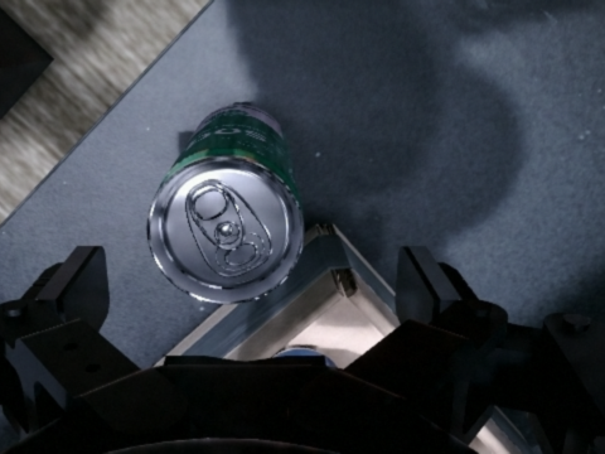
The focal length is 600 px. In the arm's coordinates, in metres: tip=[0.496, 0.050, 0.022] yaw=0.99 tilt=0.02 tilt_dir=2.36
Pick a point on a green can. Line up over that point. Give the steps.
Green can: at (236, 155)
Spot straight below the gripper: (253, 244)
Error right in the picture: about -0.005 m
Error up in the picture: about 0.031 m
Picture right, in the arm's axes = (cos(yaw), sin(yaw)) = (cos(0.99), sin(0.99)) = (0.549, 0.836)
Picture up, in the arm's axes = (-sin(yaw), cos(yaw)) = (-0.836, 0.549)
Move = error right * picture right + error up * picture up = -0.005 * (0.549, 0.836) + 0.031 * (-0.836, 0.549) = (-0.029, 0.013) m
Goal = tip + move = (0.496, 0.050) + (-0.029, 0.013) = (0.467, 0.063) m
Distance to move = sqrt((-0.029)^2 + 0.013^2) = 0.032 m
Lined up before moving (within 0.02 m)? 0.032 >= 0.02, so no
